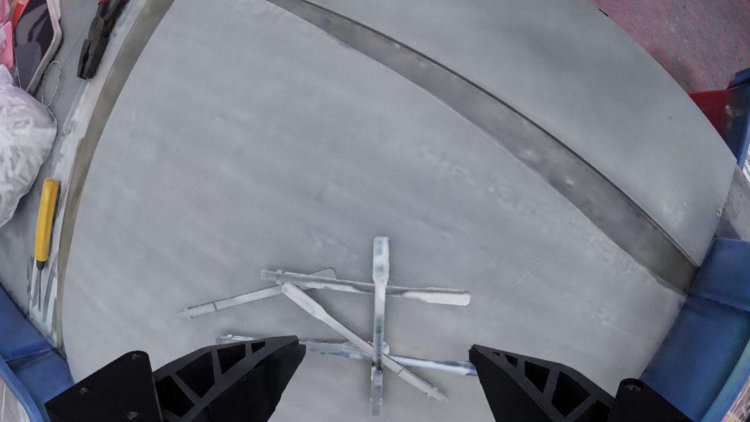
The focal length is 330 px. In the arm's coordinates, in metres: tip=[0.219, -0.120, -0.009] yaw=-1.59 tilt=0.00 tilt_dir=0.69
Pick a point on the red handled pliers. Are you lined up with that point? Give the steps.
Red handled pliers: pixel (95, 49)
Spot straight below the gripper: (389, 318)
Offset right in the picture ≈ -0.220 m
Offset up in the picture ≈ 0.163 m
Picture right, in the arm's axes = (cos(yaw), sin(yaw)) = (cos(-1.59), sin(-1.59)) = (-0.019, -1.000)
Picture up, in the arm's axes = (-sin(yaw), cos(yaw)) = (1.000, -0.019)
Move = offset right * picture right + offset up * picture up = -0.220 * (-0.019, -1.000) + 0.163 * (1.000, -0.019) = (0.167, 0.217) m
Goal = tip + move = (0.219, -0.120) + (0.167, 0.217) = (0.386, 0.097) m
Length of the move = sqrt(0.167^2 + 0.217^2) = 0.274 m
Lined up (within 0.02 m)? 0.274 >= 0.02, so no
